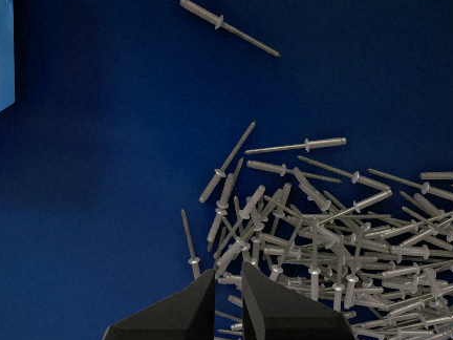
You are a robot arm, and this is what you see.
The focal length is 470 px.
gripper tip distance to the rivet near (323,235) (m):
0.064
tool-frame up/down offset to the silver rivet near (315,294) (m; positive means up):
-0.034
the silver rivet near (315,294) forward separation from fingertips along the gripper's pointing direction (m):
0.040
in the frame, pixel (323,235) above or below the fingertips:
above
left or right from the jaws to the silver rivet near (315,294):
right
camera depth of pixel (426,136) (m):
0.214
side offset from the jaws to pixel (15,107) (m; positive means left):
+0.095
